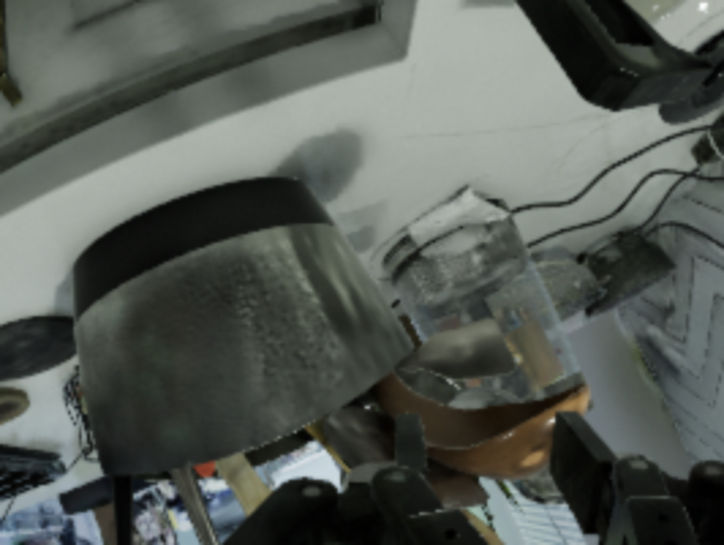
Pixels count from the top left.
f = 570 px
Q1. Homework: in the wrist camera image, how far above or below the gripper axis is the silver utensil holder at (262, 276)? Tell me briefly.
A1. Moving 2.8 centimetres up aligns it.

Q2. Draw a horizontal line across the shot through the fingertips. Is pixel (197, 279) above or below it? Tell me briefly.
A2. Pixel (197, 279) appears above the fingertips in the shot.

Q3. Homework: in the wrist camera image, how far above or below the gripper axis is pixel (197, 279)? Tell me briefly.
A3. Moving 2.8 centimetres up aligns it.

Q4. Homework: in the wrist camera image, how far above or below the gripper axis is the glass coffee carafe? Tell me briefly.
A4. Moving 16.8 centimetres up aligns it.

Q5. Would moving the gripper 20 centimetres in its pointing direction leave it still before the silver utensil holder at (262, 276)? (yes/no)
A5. no

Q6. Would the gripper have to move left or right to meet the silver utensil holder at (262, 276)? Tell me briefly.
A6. Left, I think.

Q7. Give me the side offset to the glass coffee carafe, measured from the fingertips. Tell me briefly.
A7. Should be 9.7 centimetres right.

